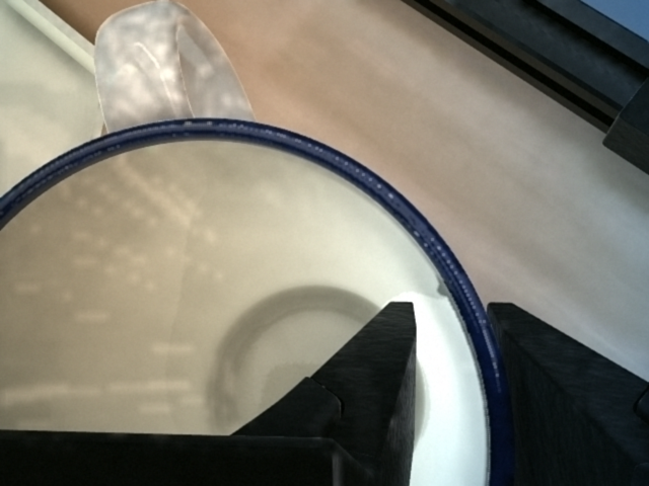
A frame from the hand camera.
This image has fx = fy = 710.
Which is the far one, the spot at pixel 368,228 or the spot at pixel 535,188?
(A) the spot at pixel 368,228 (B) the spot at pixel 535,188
(B)
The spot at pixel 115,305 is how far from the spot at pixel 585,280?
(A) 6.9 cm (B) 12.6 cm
(B)
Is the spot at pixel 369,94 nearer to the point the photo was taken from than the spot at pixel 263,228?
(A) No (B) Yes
(A)
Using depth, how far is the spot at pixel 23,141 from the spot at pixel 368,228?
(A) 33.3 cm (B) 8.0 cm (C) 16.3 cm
(C)
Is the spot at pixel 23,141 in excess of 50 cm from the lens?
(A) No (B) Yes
(A)
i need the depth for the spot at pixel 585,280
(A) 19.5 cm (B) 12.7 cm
(A)
